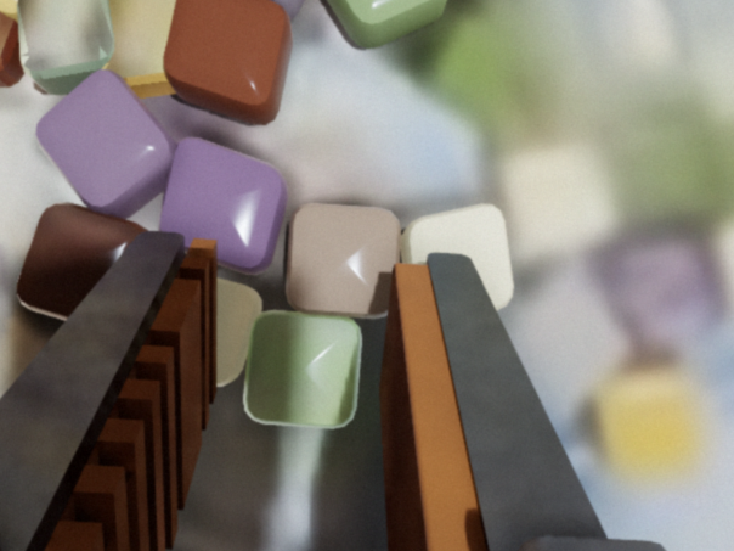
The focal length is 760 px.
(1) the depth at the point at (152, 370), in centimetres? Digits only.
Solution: 4.9
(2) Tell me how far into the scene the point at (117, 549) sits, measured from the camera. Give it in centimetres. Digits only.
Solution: 4.0
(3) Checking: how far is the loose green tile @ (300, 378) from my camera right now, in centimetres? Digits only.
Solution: 7.4
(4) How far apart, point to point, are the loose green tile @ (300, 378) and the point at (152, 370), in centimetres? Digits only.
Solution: 2.6
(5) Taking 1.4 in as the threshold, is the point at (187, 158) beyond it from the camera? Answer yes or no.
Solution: yes
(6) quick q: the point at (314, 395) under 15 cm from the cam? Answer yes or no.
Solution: yes
